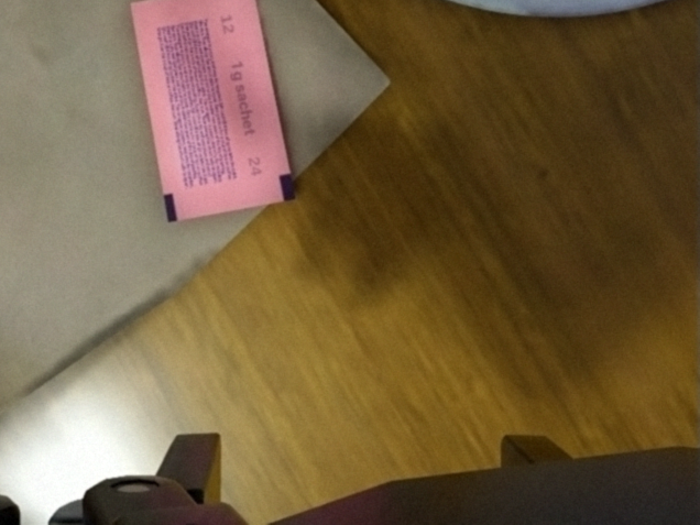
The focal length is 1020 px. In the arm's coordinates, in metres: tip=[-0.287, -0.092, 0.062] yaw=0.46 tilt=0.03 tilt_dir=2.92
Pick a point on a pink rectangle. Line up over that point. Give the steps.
Pink rectangle: at (220, 87)
Where the gripper would land: (336, 384)
Gap right in the picture ~ -0.031 m
Gap up in the picture ~ 0.081 m
Picture right, in the arm's axes = (cos(yaw), sin(yaw)) = (cos(0.46), sin(0.46)) = (0.896, 0.444)
Picture up, in the arm's axes = (-sin(yaw), cos(yaw)) = (-0.444, 0.896)
Move = gap right * picture right + gap up * picture up = -0.031 * (0.896, 0.444) + 0.081 * (-0.444, 0.896) = (-0.064, 0.059) m
Target = tip + move = (-0.287, -0.092) + (-0.064, 0.059) = (-0.351, -0.033) m
Distance to move = sqrt((-0.064)**2 + 0.059**2) = 0.087 m
Lined up to begin with (within 0.02 m)? 0.087 >= 0.02, so no
